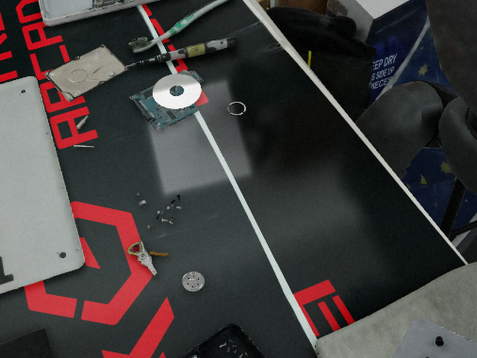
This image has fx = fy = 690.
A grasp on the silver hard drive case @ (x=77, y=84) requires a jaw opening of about 9.8 centimetres.
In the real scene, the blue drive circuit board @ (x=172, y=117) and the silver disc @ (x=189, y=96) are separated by 4.2 centimetres, point to point.
